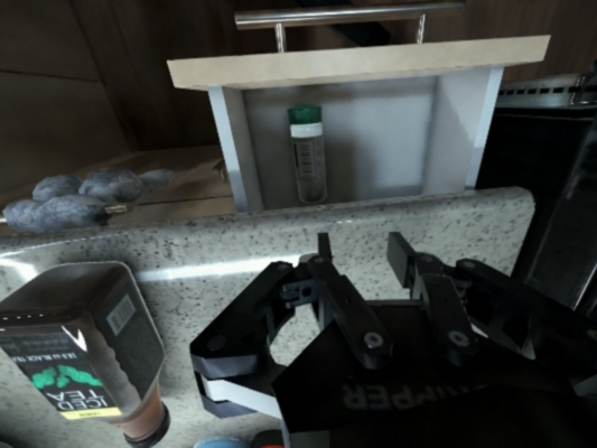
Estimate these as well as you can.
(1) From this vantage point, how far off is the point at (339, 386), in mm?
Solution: 65 mm
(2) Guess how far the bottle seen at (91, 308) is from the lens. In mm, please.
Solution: 182 mm
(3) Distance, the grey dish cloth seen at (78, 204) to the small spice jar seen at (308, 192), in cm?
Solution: 24.8 cm
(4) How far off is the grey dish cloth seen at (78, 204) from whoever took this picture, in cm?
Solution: 27.7 cm
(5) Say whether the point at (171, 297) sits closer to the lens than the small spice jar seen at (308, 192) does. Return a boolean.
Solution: True
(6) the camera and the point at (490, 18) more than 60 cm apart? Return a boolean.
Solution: True
